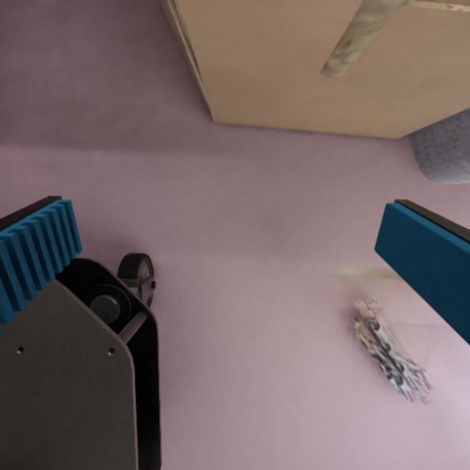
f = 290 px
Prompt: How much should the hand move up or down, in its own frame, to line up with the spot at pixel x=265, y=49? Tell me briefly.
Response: You'd move 3.9 inches up.

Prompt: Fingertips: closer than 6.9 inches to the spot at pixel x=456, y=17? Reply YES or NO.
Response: NO.

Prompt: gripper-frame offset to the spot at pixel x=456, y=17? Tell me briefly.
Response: It's 9.3 inches right, 4.4 inches up and 11.6 inches forward.

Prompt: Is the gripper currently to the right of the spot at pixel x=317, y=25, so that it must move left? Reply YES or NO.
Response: NO.

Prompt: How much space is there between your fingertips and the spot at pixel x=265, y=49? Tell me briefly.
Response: I'd put it at 16.0 inches.

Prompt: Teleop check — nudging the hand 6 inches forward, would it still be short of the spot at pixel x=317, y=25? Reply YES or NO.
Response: YES.

